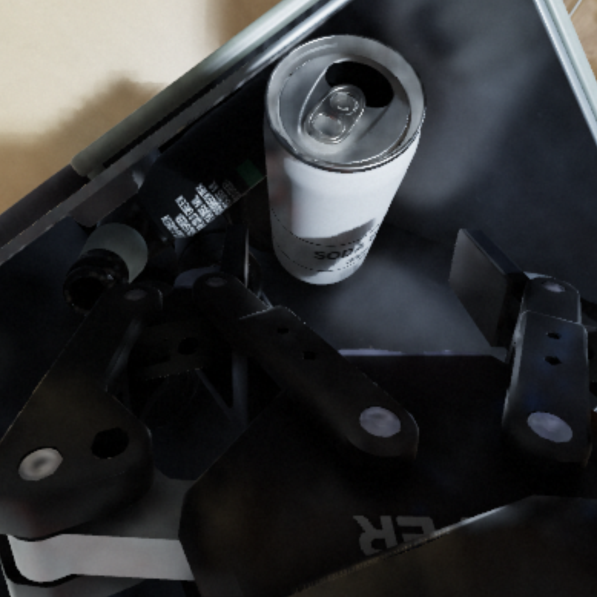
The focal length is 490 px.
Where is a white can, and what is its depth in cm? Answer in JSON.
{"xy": [330, 212], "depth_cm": 18.5}
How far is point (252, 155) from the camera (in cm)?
26.8
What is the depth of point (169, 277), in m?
0.354
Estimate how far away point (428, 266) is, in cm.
24.9
